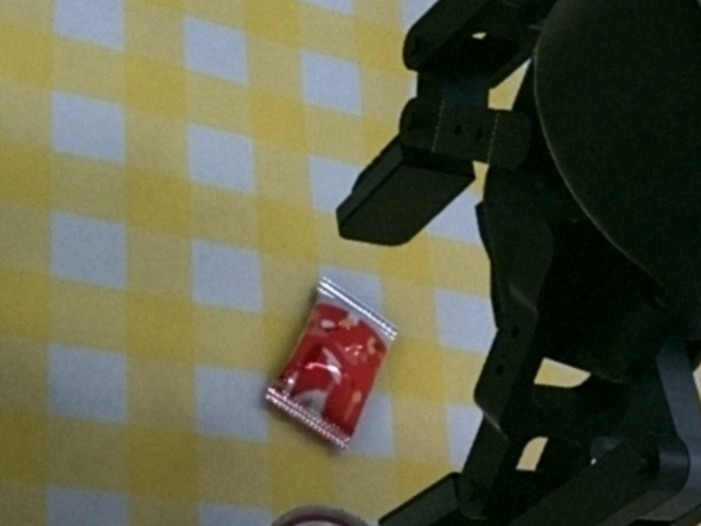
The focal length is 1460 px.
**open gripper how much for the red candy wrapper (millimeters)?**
33

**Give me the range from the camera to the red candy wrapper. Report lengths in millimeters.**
551

